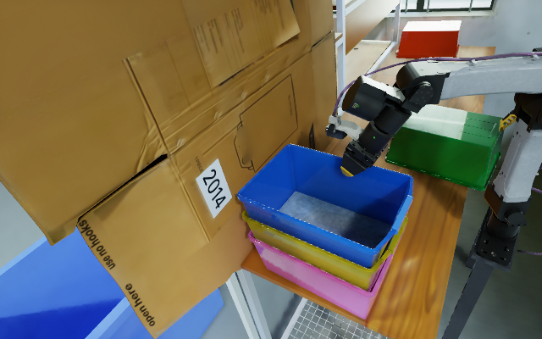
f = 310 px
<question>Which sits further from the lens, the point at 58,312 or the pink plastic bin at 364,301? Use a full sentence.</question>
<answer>Between the pink plastic bin at 364,301 and the point at 58,312, the one lying at greater depth is the point at 58,312.</answer>
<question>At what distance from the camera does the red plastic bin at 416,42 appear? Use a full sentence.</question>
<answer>The photo places the red plastic bin at 416,42 at a depth of 1.75 m.</answer>
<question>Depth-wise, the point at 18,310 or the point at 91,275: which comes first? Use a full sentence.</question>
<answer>Weighing the point at 18,310 against the point at 91,275 for camera distance, the nearer is the point at 18,310.</answer>
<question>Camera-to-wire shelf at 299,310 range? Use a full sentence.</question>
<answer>The wire shelf at 299,310 has a depth from the camera of 1.54 m.</answer>
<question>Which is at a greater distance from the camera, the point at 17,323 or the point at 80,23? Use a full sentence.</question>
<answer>In this photo, of the point at 17,323 and the point at 80,23, the more distant one is the point at 17,323.</answer>
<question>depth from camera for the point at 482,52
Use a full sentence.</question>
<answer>In camera coordinates, the point at 482,52 has a depth of 1.72 m.</answer>
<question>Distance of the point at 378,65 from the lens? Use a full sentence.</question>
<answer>The camera is separated from the point at 378,65 by 1.75 m.</answer>
